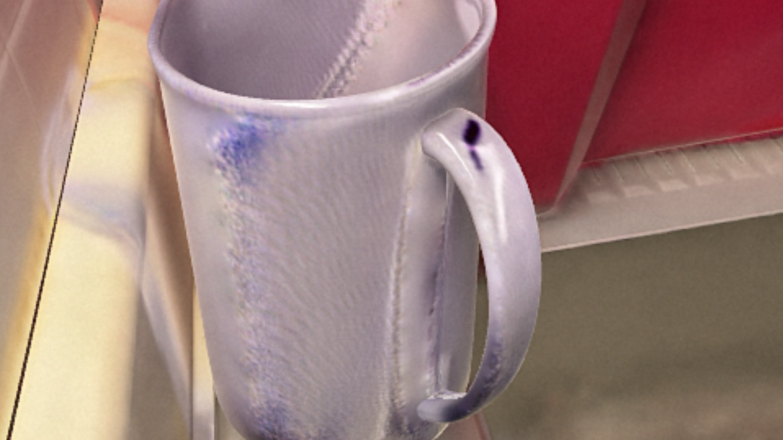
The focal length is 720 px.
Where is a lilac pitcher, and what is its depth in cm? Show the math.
Position in the image: (316, 298)
Endpoints: (186, 227), (518, 164)
Span in pixels = sqrt((518 - 186)**2 + (227 - 164)**2) = 338 px
Real span ~ 10.2 cm
Depth = focal length * real span / span in pixels = 720 * 10.2 / 338 = 21.7 cm
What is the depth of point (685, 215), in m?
0.349
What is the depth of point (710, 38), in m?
0.306
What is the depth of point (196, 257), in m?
0.242
